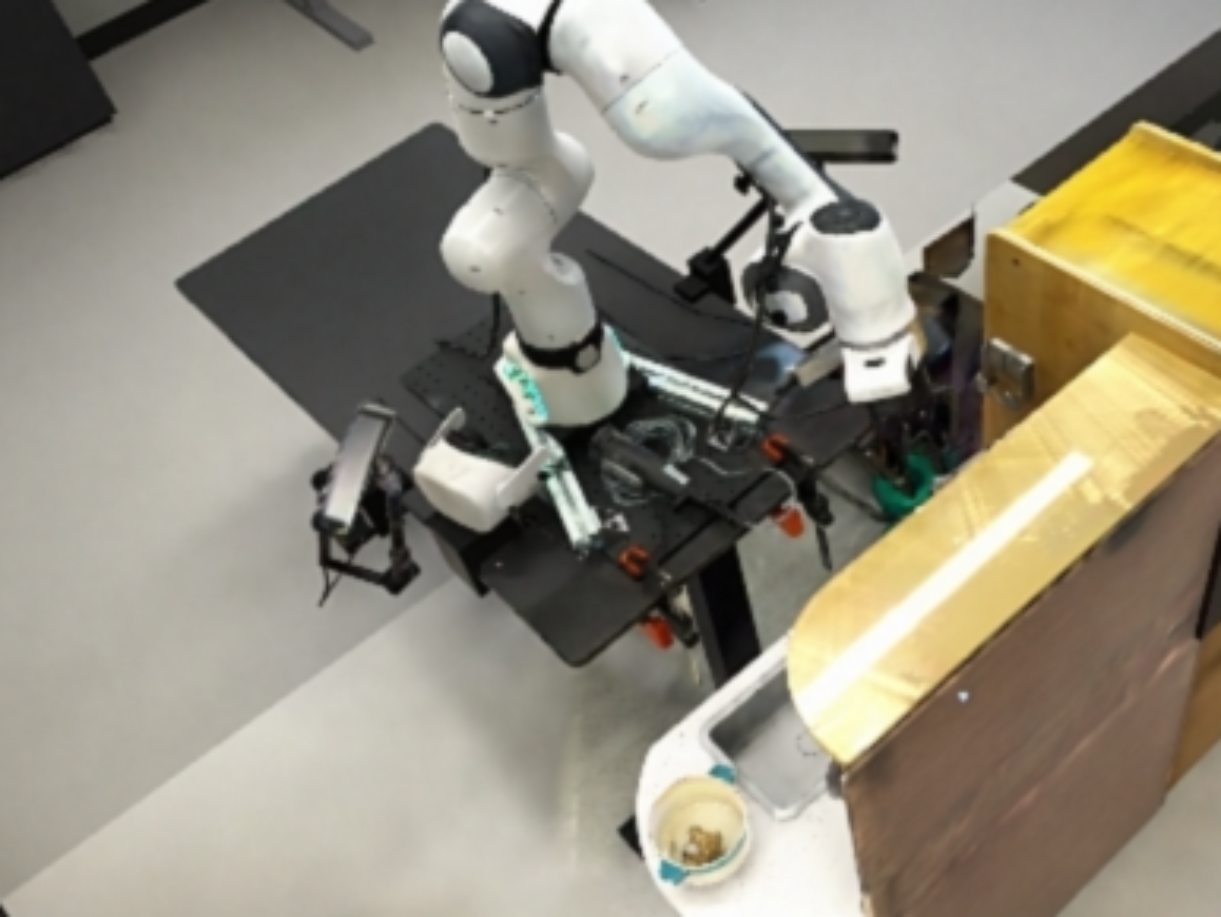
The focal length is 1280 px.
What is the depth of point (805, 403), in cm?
187.9
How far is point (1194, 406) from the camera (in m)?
1.391
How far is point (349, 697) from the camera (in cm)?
254.5
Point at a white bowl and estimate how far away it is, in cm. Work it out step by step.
Pixel: (665, 826)
Opposite edges: (685, 778), (713, 881)
Size in pixels = √((713 − 685)² + (881 − 778)²) = 107 px
Real size ≈ 13.5 cm
Distance = focal length × real size ÷ size in pixels = 1280 × 13.5 ÷ 107 = 161.5 cm
